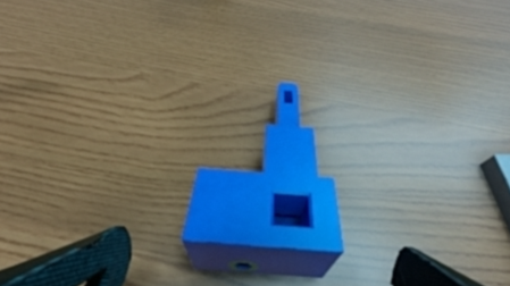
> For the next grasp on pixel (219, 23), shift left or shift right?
Left
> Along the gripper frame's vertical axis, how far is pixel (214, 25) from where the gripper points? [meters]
0.072 meters up
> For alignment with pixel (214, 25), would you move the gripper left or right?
Left
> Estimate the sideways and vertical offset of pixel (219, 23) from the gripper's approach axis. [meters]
0.041 meters left and 0.073 meters up
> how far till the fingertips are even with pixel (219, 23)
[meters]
0.179 meters
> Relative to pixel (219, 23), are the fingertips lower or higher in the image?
Lower
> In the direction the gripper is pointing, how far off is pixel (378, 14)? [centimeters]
20.4 centimeters
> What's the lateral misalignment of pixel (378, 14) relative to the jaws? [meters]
0.091 meters right
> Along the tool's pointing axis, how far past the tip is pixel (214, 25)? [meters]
0.176 meters
